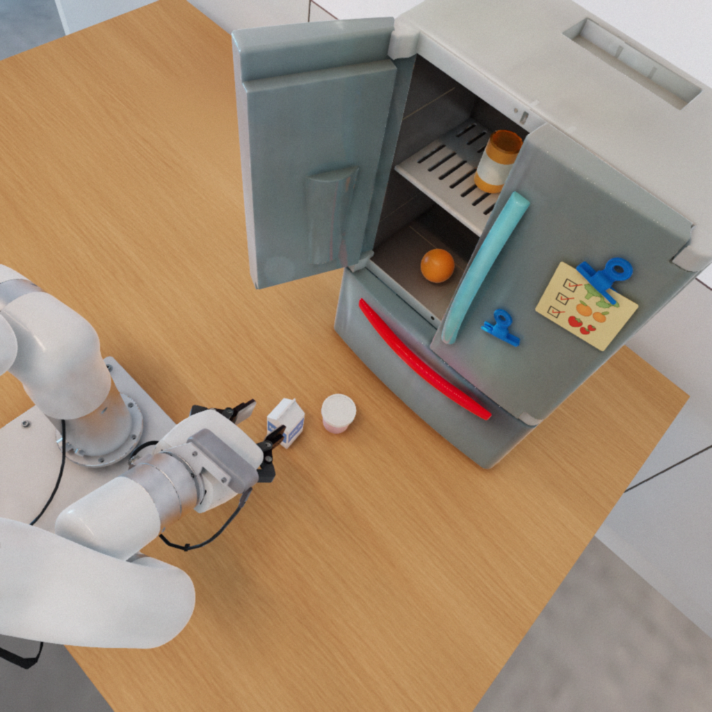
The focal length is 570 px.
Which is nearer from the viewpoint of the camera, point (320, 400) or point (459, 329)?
point (459, 329)

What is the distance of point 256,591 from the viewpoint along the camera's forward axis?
0.825 meters

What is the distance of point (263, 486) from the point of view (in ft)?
2.952

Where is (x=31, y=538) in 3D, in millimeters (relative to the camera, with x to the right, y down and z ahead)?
(-278, 156, 490)

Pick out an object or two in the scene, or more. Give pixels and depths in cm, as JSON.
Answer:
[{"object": "checklist note", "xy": [569, 297], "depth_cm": 57.8}, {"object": "rounded orange toy", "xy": [435, 261], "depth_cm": 82.6}, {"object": "blue clip magnet", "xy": [503, 327], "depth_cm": 67.7}]

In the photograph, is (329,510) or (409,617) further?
(329,510)

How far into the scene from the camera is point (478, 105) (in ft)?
2.581

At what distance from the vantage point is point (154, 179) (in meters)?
1.180

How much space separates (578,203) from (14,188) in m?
1.079

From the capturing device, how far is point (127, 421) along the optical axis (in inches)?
34.01

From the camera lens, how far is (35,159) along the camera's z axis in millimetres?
1163

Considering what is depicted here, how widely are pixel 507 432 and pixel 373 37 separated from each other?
540mm

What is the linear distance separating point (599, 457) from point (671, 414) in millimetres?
186

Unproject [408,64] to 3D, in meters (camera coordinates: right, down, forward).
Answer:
(0.055, -0.304, 0.596)

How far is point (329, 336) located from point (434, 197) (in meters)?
0.396

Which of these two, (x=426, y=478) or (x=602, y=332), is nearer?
(x=602, y=332)

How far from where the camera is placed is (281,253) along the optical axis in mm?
761

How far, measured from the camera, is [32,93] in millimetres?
1253
